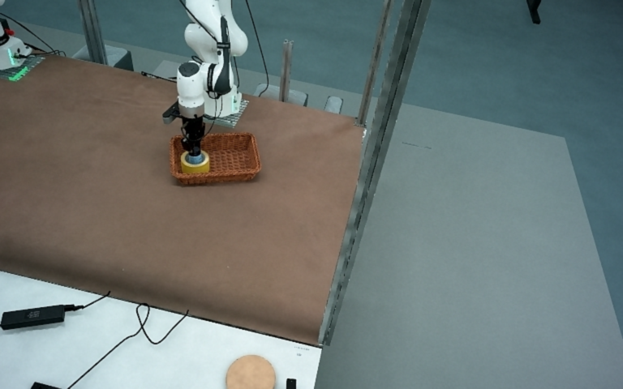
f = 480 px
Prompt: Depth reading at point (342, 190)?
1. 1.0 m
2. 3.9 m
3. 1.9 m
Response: 3

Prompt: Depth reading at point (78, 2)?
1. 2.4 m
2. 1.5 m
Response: 1

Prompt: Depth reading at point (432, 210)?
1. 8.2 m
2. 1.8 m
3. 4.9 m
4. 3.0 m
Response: 4

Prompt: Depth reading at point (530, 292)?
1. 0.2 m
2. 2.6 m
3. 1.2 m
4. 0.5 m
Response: 2

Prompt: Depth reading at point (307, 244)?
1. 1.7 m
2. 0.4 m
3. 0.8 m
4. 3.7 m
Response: 1

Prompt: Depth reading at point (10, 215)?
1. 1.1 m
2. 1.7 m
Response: 2

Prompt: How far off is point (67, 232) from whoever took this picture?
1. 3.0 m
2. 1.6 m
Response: 2

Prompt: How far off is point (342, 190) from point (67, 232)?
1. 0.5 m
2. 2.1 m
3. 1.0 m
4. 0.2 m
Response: 3

